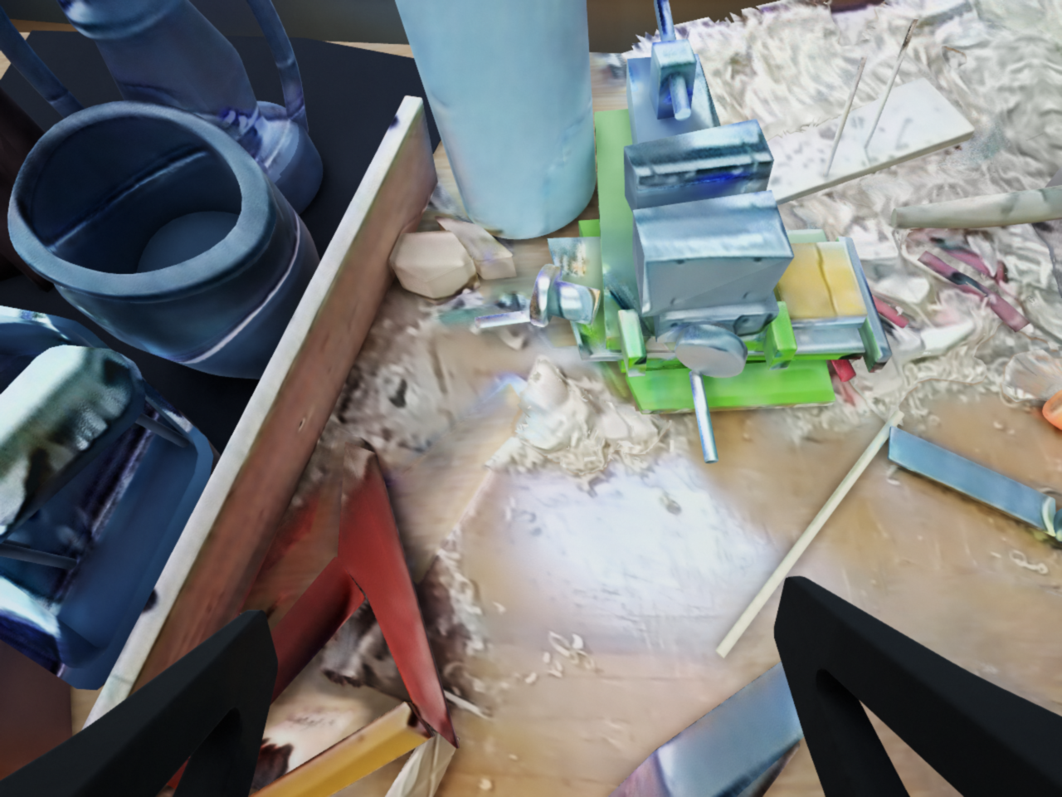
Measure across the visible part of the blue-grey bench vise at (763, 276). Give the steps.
Physical size: about 22.6 cm
Endpoints: (597, 179), (891, 351)
Size in the image = sqrt((891 - 597)^2 + (351 - 179)^2) = 341 px
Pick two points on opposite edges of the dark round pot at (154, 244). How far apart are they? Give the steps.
Physical size: about 14.3 cm
Endpoints: (109, 333), (216, 125)
Size in the image = sqrt((216 - 109)^2 + (333 - 125)^2) = 234 px
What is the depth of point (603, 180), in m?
0.446
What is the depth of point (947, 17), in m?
0.526
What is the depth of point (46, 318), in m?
0.373
